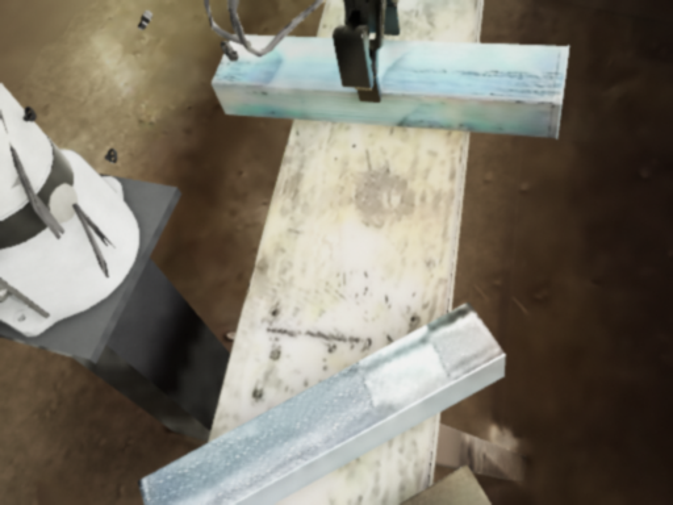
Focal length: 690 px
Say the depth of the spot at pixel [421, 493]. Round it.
0.51m.
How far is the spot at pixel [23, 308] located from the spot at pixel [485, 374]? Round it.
0.45m.
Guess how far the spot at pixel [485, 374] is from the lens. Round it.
0.54m.
